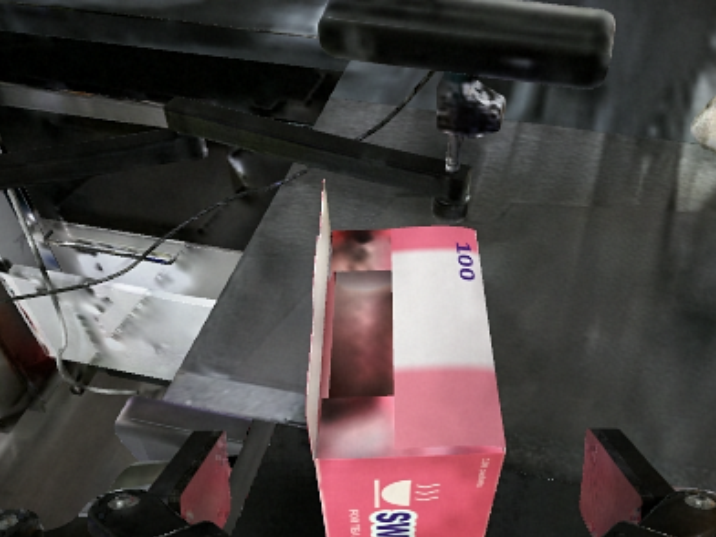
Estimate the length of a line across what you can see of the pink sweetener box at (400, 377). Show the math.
True span ≈ 7.2 cm
Endpoints: (307, 377), (494, 377)
Span in the image = 494 − 307 = 187 px
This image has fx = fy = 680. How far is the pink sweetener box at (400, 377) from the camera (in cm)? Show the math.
Depth = focal length × true span / span in the image = 680 × 7.2 / 187 = 26.2 cm
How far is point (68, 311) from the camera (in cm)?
133.4
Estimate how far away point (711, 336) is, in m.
0.479
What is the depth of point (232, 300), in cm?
50.3
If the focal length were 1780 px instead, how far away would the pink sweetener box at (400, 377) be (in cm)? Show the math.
Depth = focal length × true span / span in the image = 1780 × 7.2 / 187 = 68.5 cm
